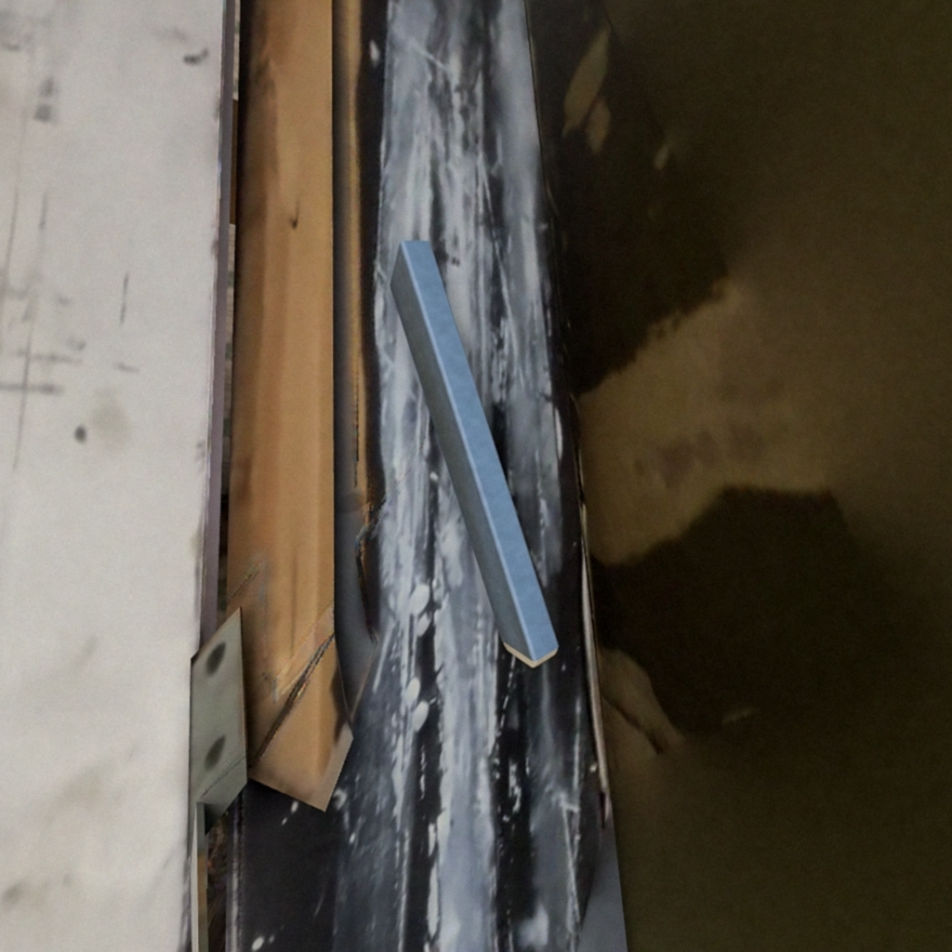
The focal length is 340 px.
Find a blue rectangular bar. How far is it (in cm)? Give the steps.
Location: (421, 296)
Edge pixels: (402, 240), (537, 665)
Size in pixels = sqrt((537 - 402)^2 + (665 - 240)^2) = 446 px
True size ≈ 22.1 cm
Depth = focal length * true size / size in pixels = 340 * 22.1 / 446 = 16.8 cm
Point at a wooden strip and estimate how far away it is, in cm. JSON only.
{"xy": [279, 452], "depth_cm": 14.8}
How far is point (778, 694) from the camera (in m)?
0.137
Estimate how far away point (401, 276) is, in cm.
18.1
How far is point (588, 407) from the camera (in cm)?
23.3
